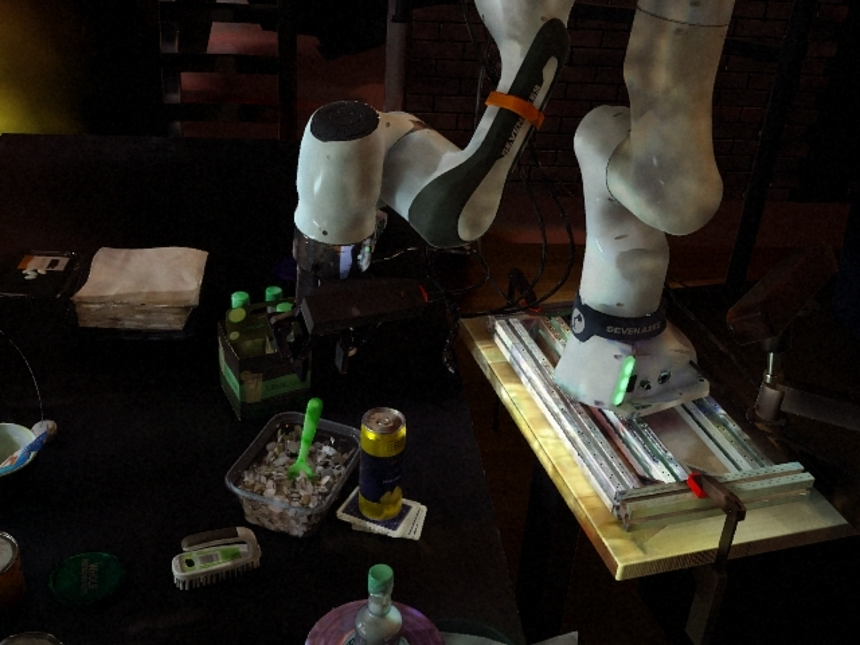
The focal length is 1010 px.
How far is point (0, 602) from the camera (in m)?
1.14
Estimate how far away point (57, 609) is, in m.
1.17
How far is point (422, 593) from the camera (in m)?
1.22
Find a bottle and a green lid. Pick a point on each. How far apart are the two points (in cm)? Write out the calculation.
Bottle: at (387, 622), depth ≈ 104.0 cm
Green lid: at (104, 567), depth ≈ 121.8 cm
Gap across the image ≈ 35.1 cm
Depth gap = 121.8 - 104.0 = 17.8 cm
Distance = sqrt(gap across the image^2 + depth gap^2) = sqrt(35.1^2 + 17.8^2) = 39.4 cm
